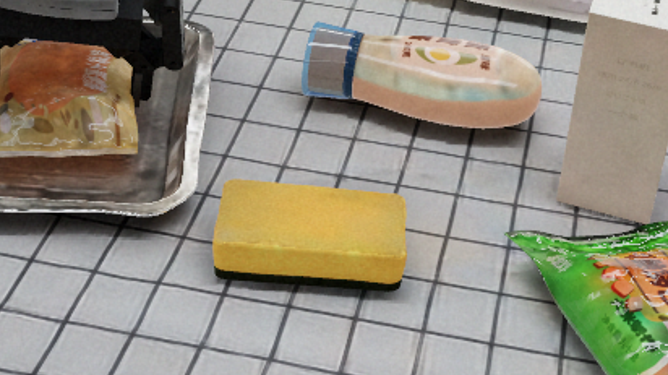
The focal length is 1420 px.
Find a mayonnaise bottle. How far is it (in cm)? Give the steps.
Pixel: (506, 83)
Endpoints: (355, 65), (541, 96)
Apparent size = sqrt((541 - 355)^2 + (96 - 65)^2) = 189 px
Real size: about 12.6 cm
Depth = focal length * real size / apparent size = 1420 * 12.6 / 189 = 94.7 cm
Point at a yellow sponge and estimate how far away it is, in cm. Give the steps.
Pixel: (313, 255)
Endpoints: (214, 228), (404, 242)
Apparent size = sqrt((404 - 214)^2 + (242 - 228)^2) = 191 px
Real size: about 10.8 cm
Depth = focal length * real size / apparent size = 1420 * 10.8 / 191 = 80.3 cm
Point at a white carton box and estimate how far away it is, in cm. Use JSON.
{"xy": [616, 62], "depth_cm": 83.9}
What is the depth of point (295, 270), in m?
0.81
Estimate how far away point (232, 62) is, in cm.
102.4
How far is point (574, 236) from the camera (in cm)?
87.7
